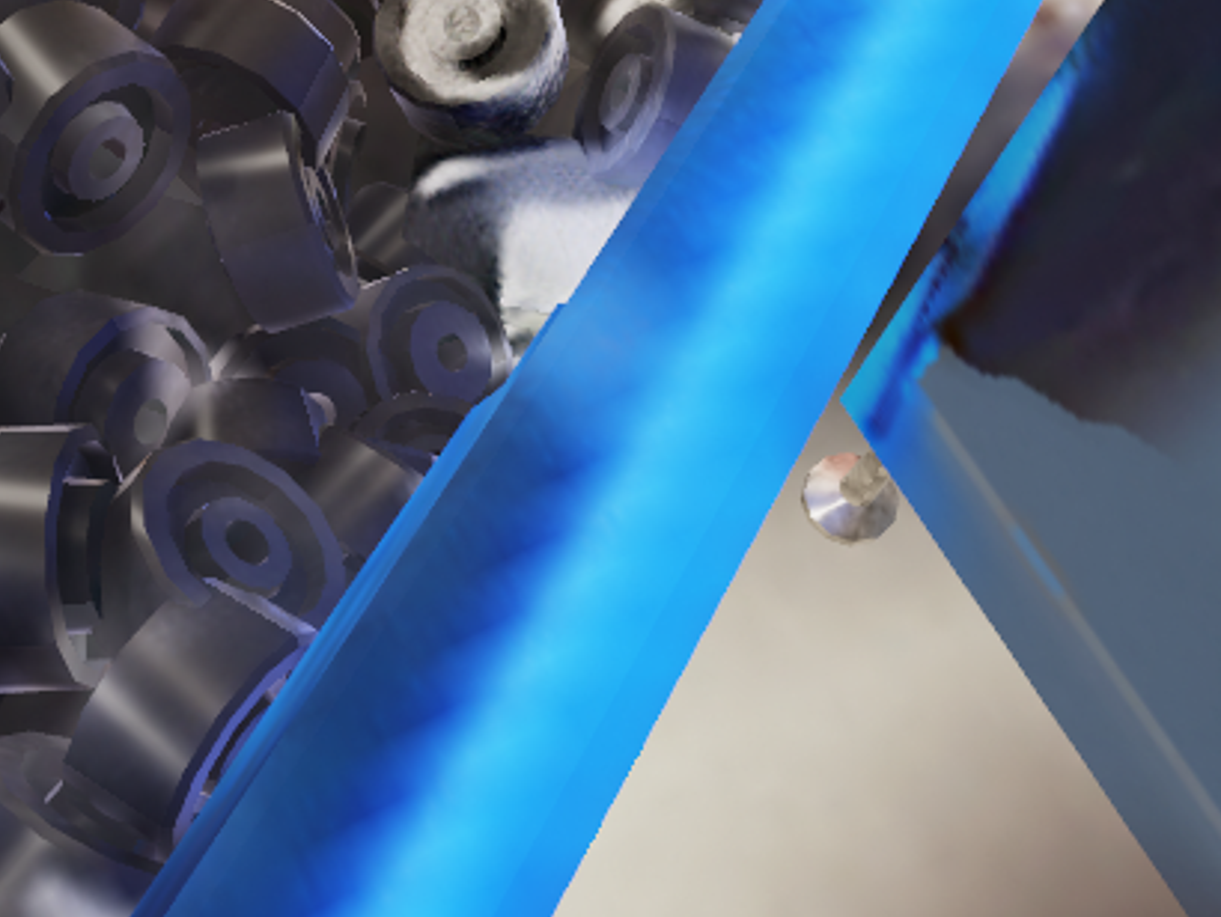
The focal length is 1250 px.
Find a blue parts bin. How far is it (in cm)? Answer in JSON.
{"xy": [469, 841], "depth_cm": 7.1}
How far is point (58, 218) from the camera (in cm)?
15.6
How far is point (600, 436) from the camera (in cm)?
8.1
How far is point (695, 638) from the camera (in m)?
0.08
